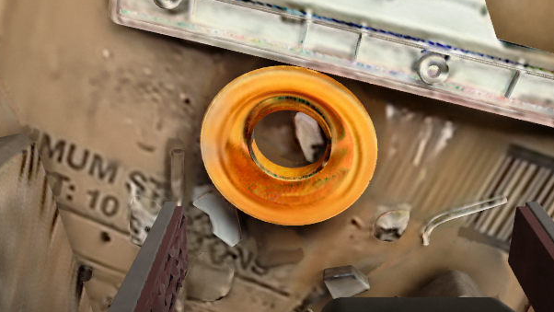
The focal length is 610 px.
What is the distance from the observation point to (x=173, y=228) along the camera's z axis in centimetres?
16.4

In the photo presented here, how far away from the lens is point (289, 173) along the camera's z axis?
0.248m

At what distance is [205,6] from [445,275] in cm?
14.6

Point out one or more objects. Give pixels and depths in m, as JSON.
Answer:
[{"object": "small grey block", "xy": [336, 277], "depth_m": 0.261}]

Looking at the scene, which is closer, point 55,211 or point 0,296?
point 0,296

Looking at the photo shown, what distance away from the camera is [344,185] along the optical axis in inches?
9.35

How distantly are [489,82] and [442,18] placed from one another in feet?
0.096

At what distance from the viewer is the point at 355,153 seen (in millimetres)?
233

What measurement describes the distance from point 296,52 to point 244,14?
0.077 feet

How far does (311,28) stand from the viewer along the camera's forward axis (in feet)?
0.725

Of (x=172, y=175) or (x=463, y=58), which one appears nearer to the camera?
(x=463, y=58)

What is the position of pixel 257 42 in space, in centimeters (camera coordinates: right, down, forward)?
(-0.7, -4.2, 22.6)

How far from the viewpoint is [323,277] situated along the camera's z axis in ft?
0.866

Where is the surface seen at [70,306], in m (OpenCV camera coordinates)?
(-0.088, 0.065, 0.267)

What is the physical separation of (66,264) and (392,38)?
0.548 ft

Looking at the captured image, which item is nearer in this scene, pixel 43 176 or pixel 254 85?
pixel 254 85

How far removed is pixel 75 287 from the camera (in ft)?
0.897

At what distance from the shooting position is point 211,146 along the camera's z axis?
23.4cm
